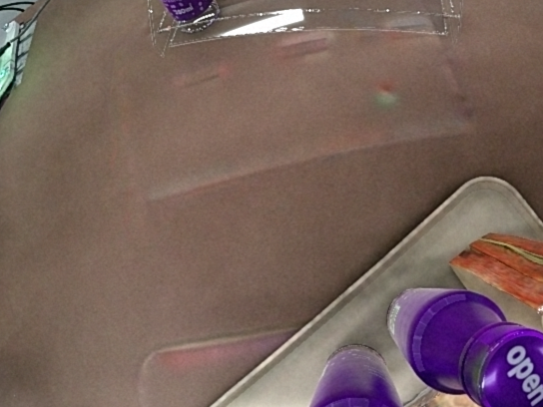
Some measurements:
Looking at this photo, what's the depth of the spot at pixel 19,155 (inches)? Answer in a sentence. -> The range from the camera to the spot at pixel 19,155 is 15.9 in.
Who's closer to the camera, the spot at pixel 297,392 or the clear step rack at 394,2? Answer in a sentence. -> Of the spot at pixel 297,392 and the clear step rack at 394,2, nearest the camera position is the spot at pixel 297,392.
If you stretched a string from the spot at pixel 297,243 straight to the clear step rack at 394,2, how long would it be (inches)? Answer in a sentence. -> A string stretched from the spot at pixel 297,243 to the clear step rack at 394,2 would measure 10.5 in.
